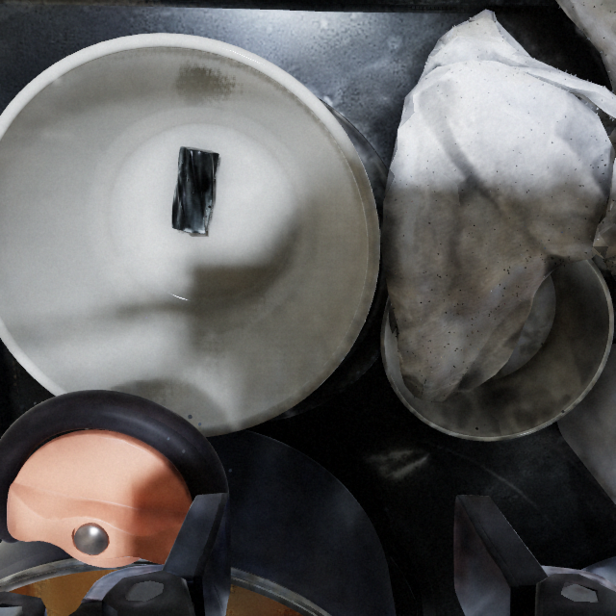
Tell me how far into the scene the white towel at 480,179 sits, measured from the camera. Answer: The white towel at 480,179 lies at roughly 0.267 meters from the camera.
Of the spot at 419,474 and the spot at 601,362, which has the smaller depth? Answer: Out of the spot at 419,474 and the spot at 601,362, closest to the camera is the spot at 601,362.
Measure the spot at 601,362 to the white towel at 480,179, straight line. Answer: A straight line from the spot at 601,362 to the white towel at 480,179 would be 0.114 meters long.
